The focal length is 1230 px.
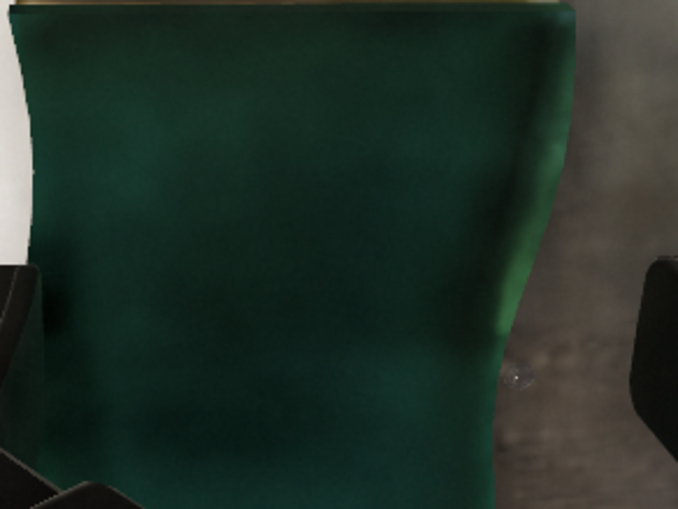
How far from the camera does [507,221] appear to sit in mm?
173

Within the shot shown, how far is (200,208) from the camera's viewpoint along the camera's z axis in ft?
0.537

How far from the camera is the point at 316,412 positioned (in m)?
0.184

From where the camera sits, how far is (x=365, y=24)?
15.5cm

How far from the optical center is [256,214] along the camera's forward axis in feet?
0.543

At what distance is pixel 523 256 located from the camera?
6.95 inches

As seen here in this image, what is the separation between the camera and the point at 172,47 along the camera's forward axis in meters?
0.152
